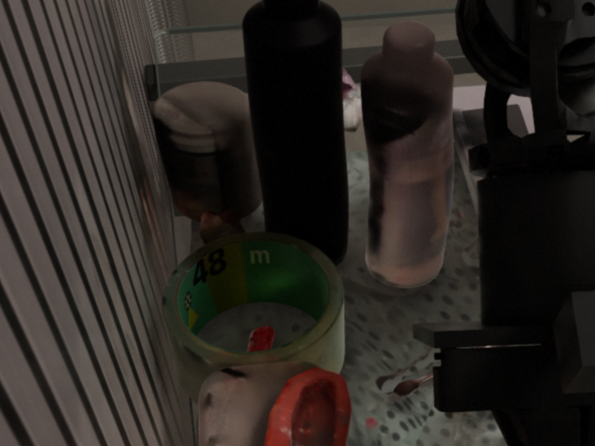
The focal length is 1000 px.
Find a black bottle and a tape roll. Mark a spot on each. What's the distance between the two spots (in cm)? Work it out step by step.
Black bottle: pixel (275, 33), depth ~ 46.4 cm
Tape roll: pixel (230, 272), depth ~ 53.4 cm
Difference across the image ~ 11.3 cm
Depth difference = 53.4 - 46.4 = 7.0 cm
Total distance = sqrt(difference across the image**2 + depth difference**2) = sqrt(11.3**2 + 7.0**2) = 13.3 cm
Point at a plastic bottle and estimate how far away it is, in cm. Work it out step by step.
Position in the image: (422, 205)
Edges: (367, 154), (454, 153)
Apparent size = sqrt((454 - 367)**2 + (154 - 153)**2) = 87 px
True size ~ 4.4 cm
Distance = focal length * true size / apparent size = 1000 * 4.4 / 87 = 50.6 cm
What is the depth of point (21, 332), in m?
0.238
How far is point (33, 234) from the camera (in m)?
0.269
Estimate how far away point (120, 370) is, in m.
0.377
